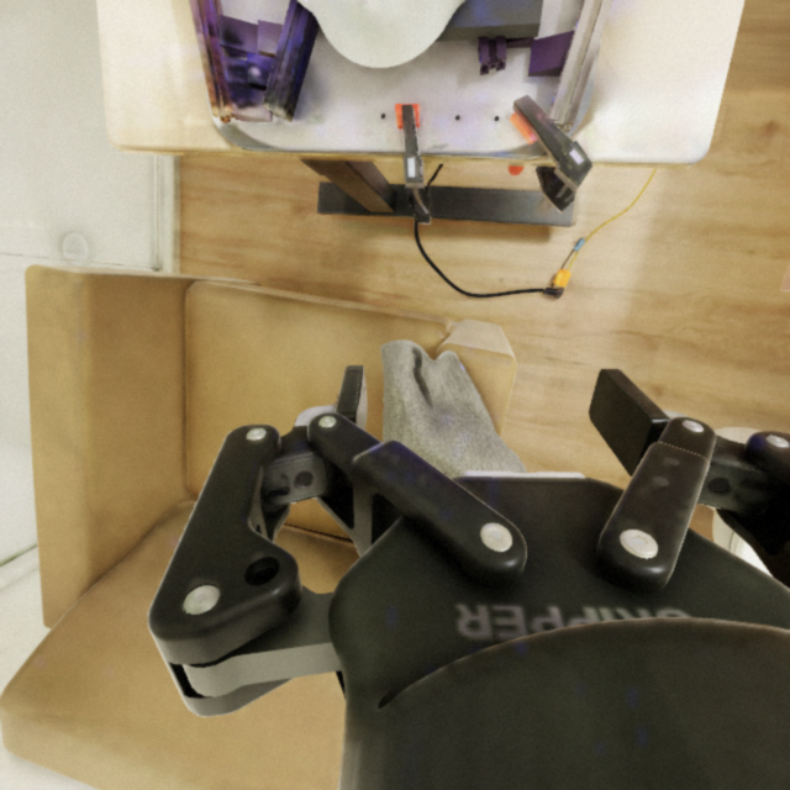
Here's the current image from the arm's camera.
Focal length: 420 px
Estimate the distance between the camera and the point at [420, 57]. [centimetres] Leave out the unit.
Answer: 43.2
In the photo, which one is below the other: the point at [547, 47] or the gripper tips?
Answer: the gripper tips
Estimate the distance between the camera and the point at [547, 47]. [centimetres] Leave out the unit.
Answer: 40.1
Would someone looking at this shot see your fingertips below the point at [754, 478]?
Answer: no
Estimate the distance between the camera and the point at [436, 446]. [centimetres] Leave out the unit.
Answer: 50.7
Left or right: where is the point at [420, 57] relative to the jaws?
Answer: left
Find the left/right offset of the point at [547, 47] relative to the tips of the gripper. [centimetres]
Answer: 10.6 right
